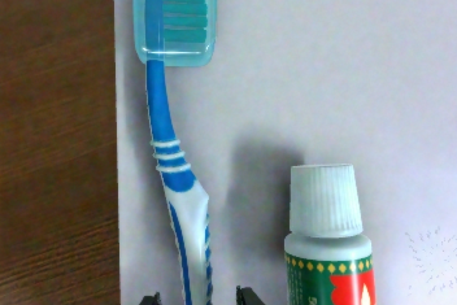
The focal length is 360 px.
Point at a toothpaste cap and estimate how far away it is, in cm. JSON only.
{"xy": [313, 188], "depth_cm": 8.9}
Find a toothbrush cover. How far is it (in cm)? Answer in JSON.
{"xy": [175, 38], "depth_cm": 9.4}
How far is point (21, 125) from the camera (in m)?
0.201
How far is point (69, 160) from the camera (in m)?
0.201
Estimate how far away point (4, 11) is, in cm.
20.2
